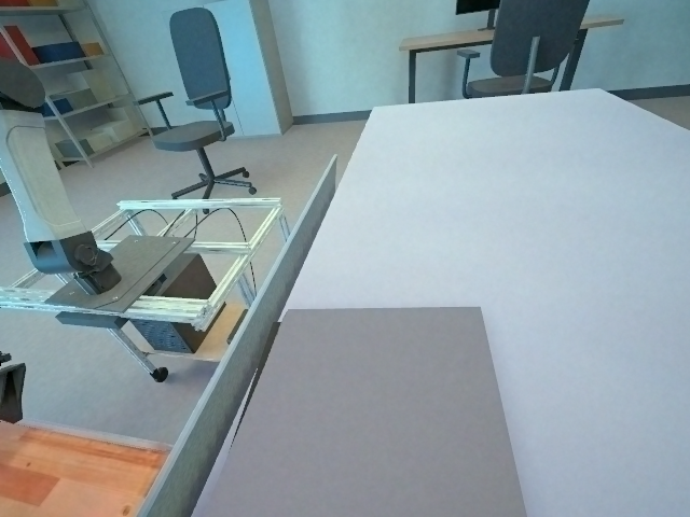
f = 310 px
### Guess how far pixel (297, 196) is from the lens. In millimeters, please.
2192

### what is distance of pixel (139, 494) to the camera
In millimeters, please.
379

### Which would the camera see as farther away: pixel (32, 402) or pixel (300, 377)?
pixel (32, 402)

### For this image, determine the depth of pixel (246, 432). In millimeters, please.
248

